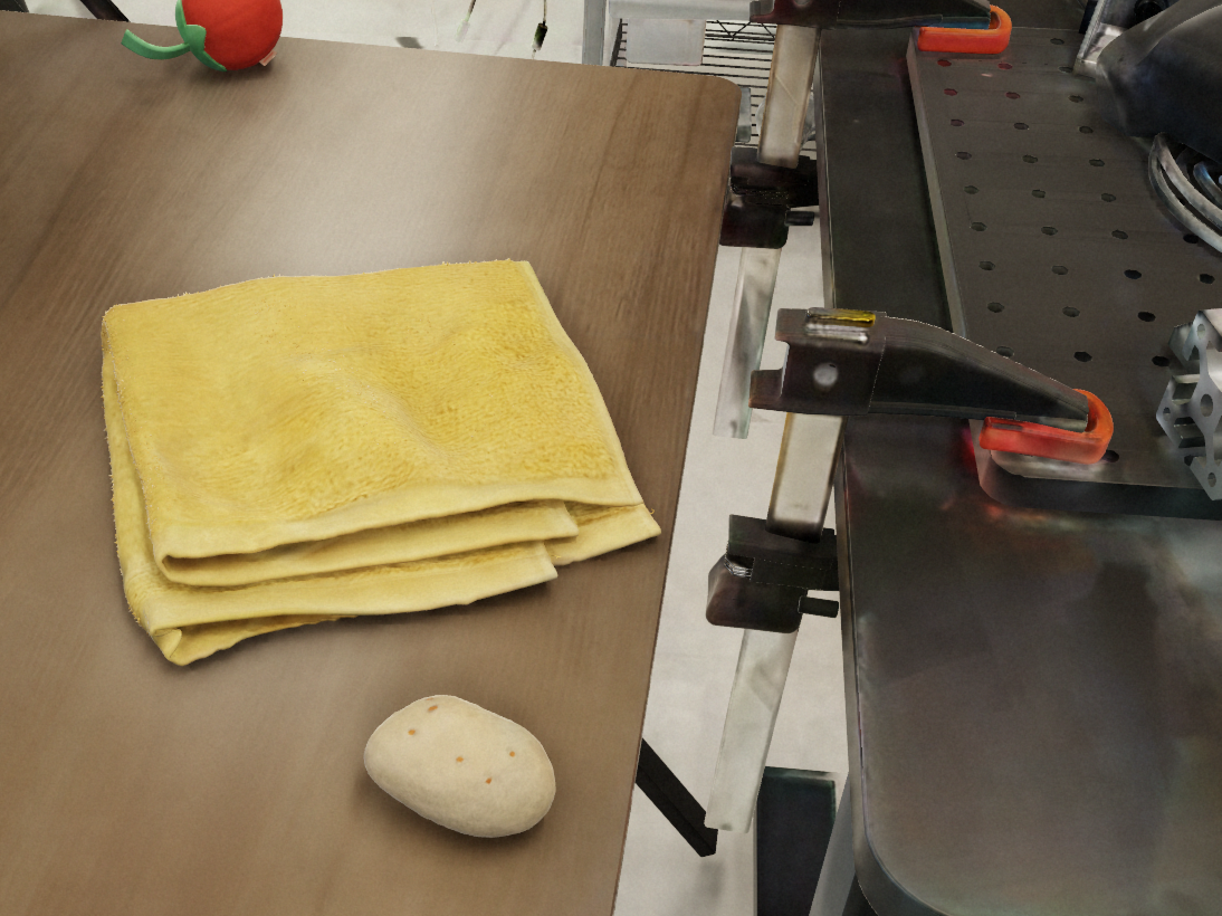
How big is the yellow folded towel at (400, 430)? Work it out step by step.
True size ≈ 18.4 cm
Edges: (114, 492), (598, 388)
Size in the image = √((598 − 114)² + (492 − 388)²) = 495 px
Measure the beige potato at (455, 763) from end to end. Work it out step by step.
True size ≈ 5.6 cm
Edges: (377, 728), (550, 806)
Size in the image = √((550 − 377)² + (806 − 728)²) = 190 px
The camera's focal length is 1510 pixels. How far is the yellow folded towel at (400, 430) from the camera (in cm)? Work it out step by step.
Depth = focal length × true size / size in the image = 1510 × 18.4 / 495 = 56.1 cm
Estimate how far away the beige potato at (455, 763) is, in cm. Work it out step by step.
Depth = focal length × true size / size in the image = 1510 × 5.6 / 190 = 44.5 cm
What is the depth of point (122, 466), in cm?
55.5
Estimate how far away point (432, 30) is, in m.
2.365
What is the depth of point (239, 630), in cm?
50.5
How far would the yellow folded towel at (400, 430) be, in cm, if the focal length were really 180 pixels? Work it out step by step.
Depth = focal length × true size / size in the image = 180 × 18.4 / 495 = 6.7 cm
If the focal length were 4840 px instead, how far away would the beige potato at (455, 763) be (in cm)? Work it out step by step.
Depth = focal length × true size / size in the image = 4840 × 5.6 / 190 = 142.7 cm
